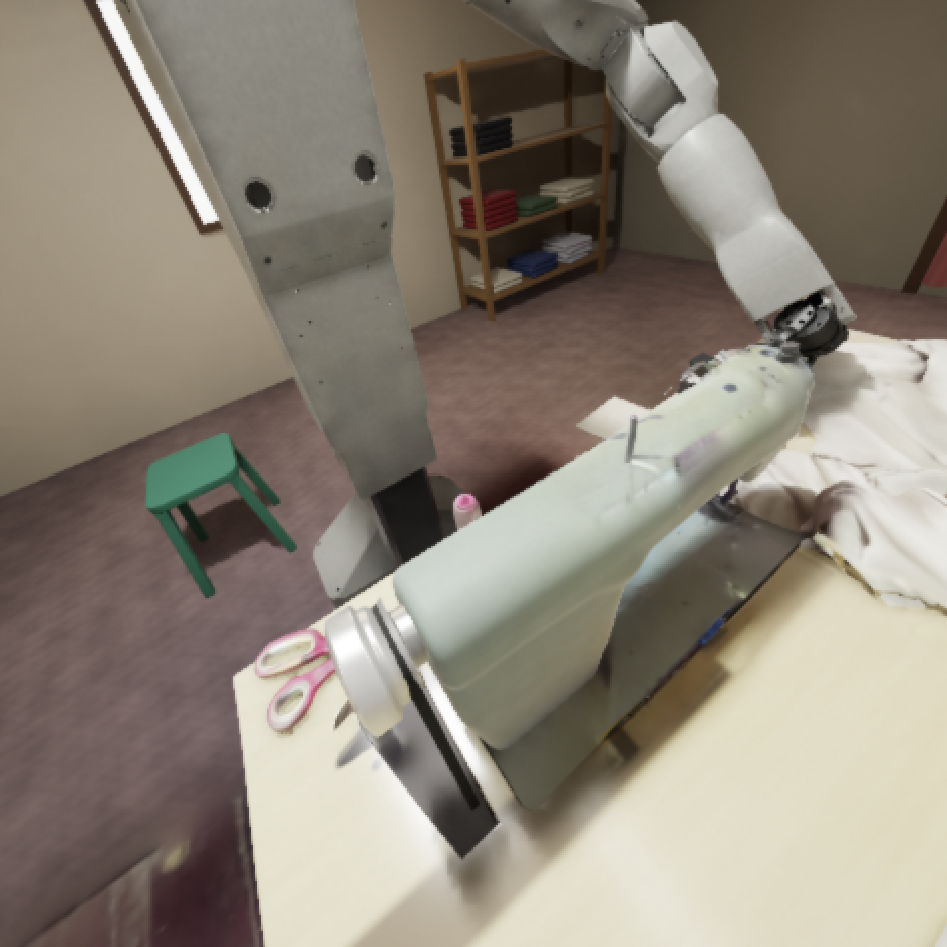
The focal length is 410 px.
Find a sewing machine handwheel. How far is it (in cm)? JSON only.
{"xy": [348, 653], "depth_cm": 26.7}
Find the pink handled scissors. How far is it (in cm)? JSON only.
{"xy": [305, 681], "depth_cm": 46.2}
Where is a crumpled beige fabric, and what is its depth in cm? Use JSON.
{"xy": [879, 538], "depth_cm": 44.7}
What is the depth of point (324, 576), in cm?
113.7
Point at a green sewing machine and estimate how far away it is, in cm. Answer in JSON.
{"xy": [532, 665], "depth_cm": 33.9}
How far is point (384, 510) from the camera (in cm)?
80.7
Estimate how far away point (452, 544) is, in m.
0.319
